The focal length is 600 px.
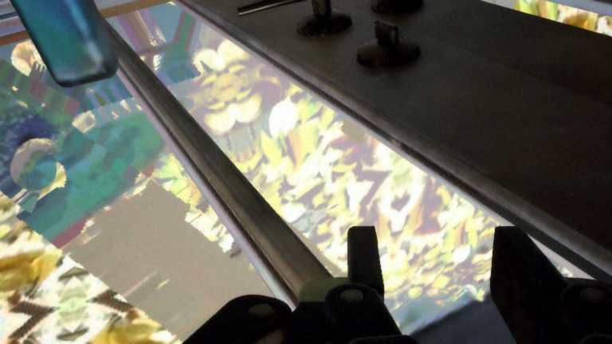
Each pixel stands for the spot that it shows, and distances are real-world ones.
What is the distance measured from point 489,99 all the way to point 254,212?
23.0 centimetres

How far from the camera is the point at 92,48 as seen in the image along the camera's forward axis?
33.3 cm

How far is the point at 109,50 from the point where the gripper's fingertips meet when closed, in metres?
0.253

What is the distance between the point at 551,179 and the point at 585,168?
0.026 meters

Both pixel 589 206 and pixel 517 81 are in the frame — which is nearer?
pixel 589 206

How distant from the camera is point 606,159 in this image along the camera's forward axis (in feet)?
1.350

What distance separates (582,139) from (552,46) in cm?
19.1

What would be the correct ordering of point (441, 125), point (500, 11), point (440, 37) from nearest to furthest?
point (441, 125)
point (440, 37)
point (500, 11)

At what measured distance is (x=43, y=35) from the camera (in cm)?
32.8

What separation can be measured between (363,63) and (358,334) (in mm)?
526

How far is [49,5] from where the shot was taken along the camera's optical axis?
1.044 feet

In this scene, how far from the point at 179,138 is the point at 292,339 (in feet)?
1.485

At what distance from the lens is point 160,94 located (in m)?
0.628

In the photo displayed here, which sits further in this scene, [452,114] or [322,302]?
[452,114]

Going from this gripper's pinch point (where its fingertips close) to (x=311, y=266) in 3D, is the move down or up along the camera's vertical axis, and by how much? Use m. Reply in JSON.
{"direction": "down", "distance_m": 0.033}

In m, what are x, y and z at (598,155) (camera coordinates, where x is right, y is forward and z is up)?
(0.202, 0.417, 0.011)

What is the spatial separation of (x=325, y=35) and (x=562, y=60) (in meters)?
0.268

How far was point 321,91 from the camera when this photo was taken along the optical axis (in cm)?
61.2

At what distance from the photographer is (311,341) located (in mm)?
118

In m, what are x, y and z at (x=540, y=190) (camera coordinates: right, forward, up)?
(0.152, 0.392, -0.012)

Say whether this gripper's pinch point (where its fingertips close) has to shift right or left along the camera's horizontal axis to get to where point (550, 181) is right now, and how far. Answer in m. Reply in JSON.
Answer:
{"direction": "right", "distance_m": 0.126}

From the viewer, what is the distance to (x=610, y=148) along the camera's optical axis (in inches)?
16.62

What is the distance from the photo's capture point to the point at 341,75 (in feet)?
1.975

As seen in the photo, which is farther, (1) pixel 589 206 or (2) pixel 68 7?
(1) pixel 589 206

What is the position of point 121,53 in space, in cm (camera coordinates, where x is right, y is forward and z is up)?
(-23.7, 77.5, 15.2)

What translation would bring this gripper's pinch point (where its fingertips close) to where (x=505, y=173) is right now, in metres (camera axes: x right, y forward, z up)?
(0.101, 0.245, 0.023)

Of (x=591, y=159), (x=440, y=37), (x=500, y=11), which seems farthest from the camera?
(x=500, y=11)
